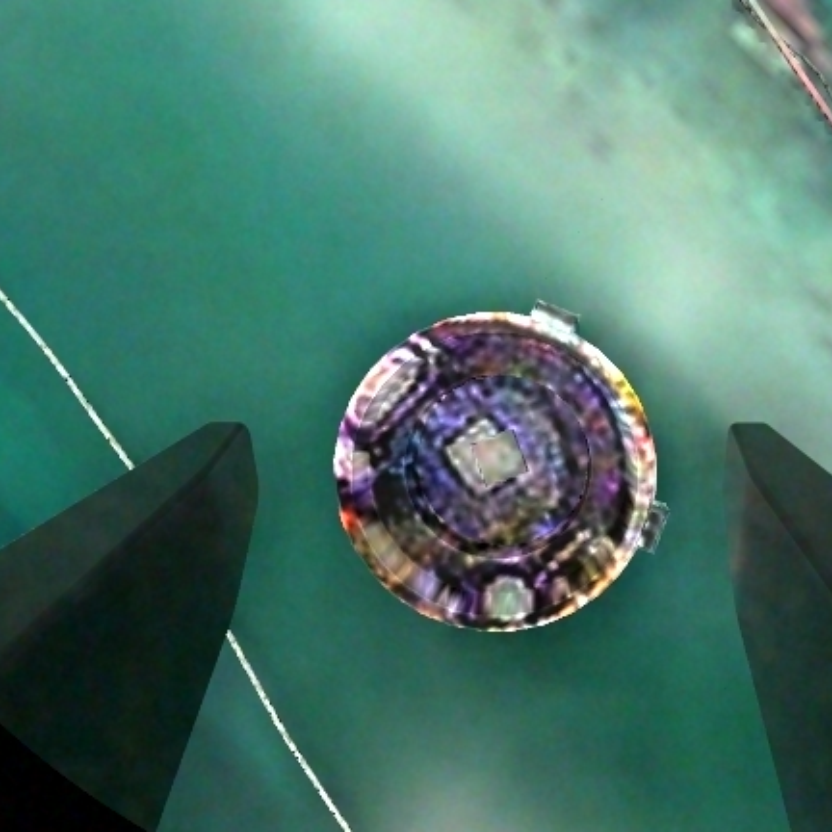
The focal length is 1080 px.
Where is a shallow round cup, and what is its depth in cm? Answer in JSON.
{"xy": [480, 574], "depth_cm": 13.6}
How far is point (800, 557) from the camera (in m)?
0.093
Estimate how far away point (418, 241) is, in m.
0.137
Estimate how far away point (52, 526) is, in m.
0.096
